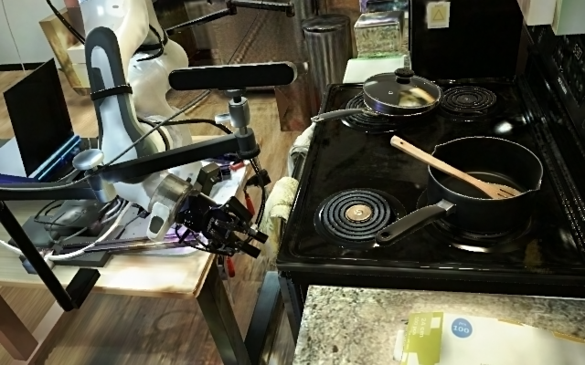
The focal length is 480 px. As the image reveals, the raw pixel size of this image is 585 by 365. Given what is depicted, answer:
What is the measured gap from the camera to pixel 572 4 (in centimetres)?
35.7

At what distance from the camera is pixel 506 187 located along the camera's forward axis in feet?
3.112

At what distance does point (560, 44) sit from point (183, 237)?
0.901 meters

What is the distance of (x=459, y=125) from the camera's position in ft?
4.025

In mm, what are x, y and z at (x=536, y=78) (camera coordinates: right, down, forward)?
(642, -276, 1256)

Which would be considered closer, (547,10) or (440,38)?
(547,10)

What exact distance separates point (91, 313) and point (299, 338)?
61.63 inches

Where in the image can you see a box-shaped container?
(379, 24)

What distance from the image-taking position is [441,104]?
4.252ft

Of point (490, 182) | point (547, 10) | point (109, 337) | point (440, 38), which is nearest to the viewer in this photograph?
point (547, 10)

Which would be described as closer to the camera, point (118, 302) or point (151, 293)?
point (151, 293)

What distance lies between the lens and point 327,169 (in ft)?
3.805

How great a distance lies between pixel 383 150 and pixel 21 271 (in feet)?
3.204

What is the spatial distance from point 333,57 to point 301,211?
1.835 m

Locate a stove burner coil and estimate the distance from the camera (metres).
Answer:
[360,210], 1.008 metres

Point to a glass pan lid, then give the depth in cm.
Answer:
(378, 95), 122.8 cm

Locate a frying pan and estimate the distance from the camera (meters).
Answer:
(359,110), 1.220 meters

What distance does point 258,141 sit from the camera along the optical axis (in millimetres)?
1563

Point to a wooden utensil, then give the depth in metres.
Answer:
[428, 159], 0.939 metres

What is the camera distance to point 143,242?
1.197 m

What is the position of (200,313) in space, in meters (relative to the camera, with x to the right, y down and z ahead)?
(-0.389, 0.555, 2.016)

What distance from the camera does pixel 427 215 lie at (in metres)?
0.839
